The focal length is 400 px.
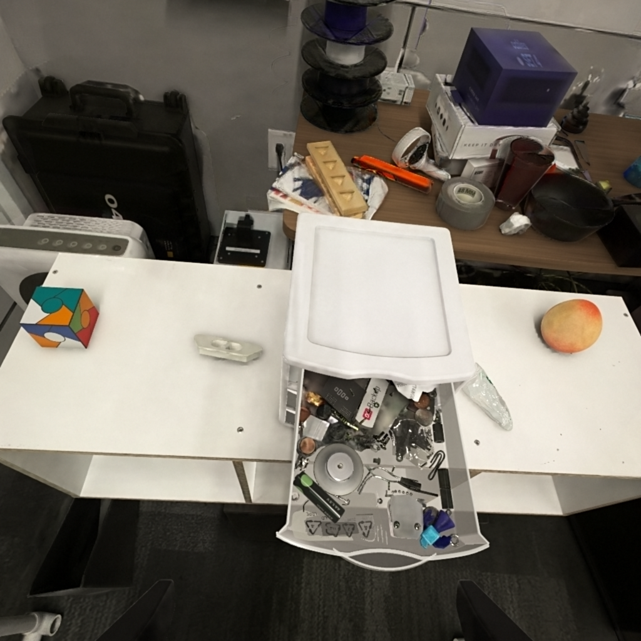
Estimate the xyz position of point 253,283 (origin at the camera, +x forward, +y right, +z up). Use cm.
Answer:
(61.8, -10.4, 5.6)

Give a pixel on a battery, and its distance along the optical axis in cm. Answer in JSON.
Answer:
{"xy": [303, 479], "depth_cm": 34.8}

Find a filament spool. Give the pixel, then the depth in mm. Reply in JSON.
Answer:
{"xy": [327, 52], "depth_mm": 916}

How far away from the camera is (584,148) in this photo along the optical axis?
1075 mm

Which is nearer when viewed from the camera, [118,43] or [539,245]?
[539,245]

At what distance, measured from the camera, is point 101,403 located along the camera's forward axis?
494 mm

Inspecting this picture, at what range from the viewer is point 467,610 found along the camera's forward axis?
0.114 meters

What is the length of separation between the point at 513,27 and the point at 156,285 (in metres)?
1.119

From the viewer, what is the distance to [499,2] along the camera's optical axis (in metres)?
1.000

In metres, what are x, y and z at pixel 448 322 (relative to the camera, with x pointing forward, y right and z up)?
(0.398, 0.127, -0.002)

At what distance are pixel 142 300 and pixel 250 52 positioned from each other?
0.907 meters

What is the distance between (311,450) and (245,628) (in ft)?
3.070

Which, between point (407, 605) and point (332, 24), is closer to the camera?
point (332, 24)

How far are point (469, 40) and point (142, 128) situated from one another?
89.2 cm

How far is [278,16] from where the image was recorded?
41.45 inches

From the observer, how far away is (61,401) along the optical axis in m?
0.491

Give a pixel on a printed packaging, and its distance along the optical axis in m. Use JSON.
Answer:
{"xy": [301, 195], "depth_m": 0.849}

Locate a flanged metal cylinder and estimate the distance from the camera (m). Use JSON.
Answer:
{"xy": [345, 471], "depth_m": 0.353}

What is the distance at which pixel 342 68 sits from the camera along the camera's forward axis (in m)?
0.903

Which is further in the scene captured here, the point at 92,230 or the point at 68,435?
the point at 92,230

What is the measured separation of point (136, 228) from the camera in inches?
47.04
